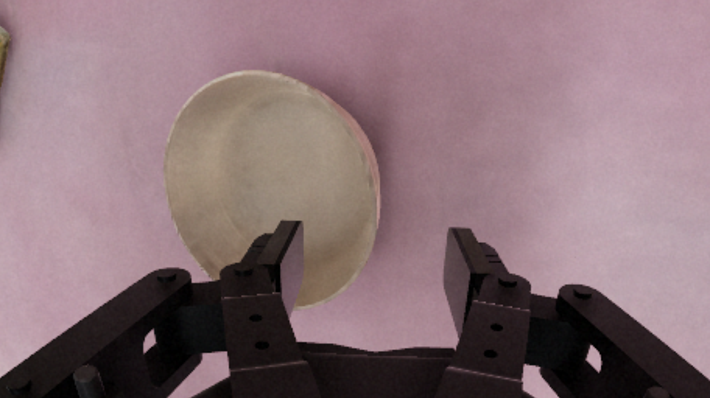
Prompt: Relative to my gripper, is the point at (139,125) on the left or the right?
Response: Left

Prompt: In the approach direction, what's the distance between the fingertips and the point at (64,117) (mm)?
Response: 183 millimetres

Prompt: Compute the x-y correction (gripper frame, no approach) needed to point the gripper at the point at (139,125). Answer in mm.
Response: 161 millimetres left; 24 millimetres up

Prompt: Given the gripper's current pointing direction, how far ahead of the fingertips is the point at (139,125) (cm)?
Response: 15.5 centimetres

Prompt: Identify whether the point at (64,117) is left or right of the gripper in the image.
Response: Left

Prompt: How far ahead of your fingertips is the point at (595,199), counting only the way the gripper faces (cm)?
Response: 6.8 centimetres

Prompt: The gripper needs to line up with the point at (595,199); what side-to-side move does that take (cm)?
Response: 10.9 centimetres right

